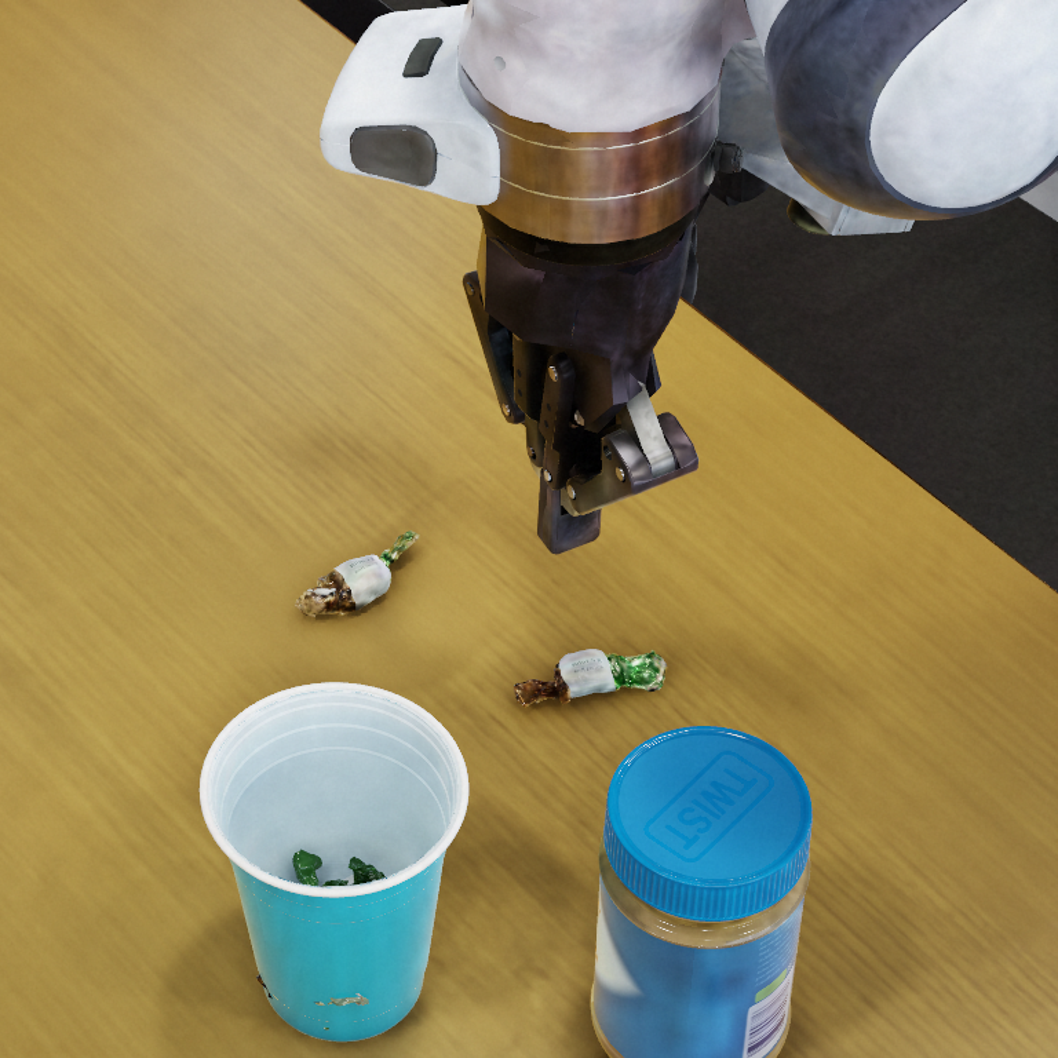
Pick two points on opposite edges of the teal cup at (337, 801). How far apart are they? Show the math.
Real span ≈ 13.3 cm
Opposite edges: (298, 686), (410, 1009)
Span in the image = sqrt((410 - 298)^2 + (1009 - 686)^2) = 342 px
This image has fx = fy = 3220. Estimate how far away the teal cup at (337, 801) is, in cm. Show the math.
Distance from the camera = focal length * real span / span in the image = 3220 * 13.3 / 342 = 125.2 cm
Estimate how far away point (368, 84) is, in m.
1.074
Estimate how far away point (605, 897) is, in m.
1.144
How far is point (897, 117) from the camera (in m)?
0.926
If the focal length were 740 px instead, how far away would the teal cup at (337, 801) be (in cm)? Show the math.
Distance from the camera = focal length * real span / span in the image = 740 * 13.3 / 342 = 28.8 cm
